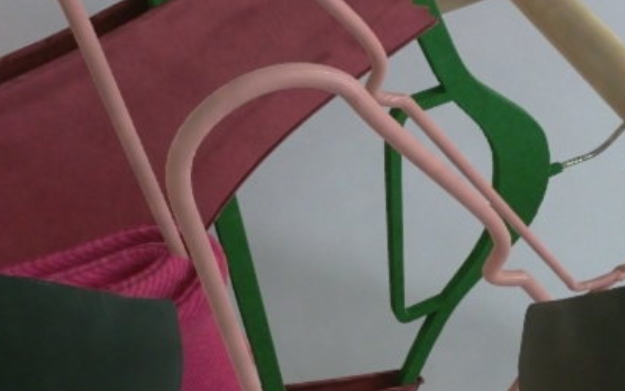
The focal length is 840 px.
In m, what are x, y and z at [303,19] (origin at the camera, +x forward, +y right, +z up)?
(0.237, -0.002, 0.050)

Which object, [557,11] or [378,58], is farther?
[557,11]

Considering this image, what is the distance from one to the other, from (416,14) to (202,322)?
0.379 feet

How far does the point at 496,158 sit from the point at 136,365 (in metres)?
0.254

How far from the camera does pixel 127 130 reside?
0.535ft

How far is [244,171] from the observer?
0.271 meters

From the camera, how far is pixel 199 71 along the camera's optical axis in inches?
9.28

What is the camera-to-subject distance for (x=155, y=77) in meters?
0.231

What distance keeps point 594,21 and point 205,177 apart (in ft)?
0.735

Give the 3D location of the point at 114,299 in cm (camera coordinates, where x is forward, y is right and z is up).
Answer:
(8.3, -1.9, -1.0)

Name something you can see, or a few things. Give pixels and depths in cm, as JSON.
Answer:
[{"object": "pink hanger", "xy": [182, 144], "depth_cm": 11.5}, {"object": "green hanger", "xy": [510, 161], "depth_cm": 32.8}, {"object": "wooden clothes rack", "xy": [586, 44], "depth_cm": 38.5}]

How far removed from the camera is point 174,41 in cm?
22.6

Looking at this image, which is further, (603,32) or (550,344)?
(603,32)

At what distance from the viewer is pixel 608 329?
0.067m

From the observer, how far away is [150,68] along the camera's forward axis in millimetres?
229

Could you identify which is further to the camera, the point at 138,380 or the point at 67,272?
the point at 67,272

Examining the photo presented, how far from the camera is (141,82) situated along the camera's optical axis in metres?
0.231

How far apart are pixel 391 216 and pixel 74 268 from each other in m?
0.154
